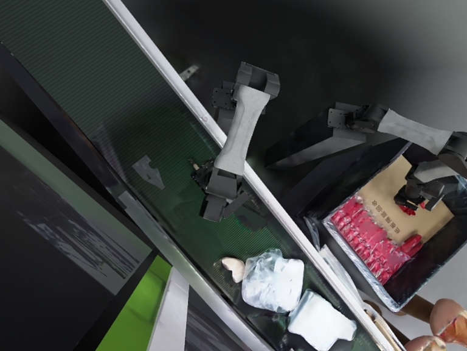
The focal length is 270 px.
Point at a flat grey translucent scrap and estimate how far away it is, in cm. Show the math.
Pixel: (143, 172)
Edges: (138, 160), (163, 188)
Size in the image = sqrt((163 - 138)^2 + (188 - 160)^2) = 38 px
Physical size ≈ 11.7 cm
Distance = focal length * physical size / size in the image = 270 * 11.7 / 38 = 83.1 cm
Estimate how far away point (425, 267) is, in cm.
119.5
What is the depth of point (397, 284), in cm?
121.7
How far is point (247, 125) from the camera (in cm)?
56.6
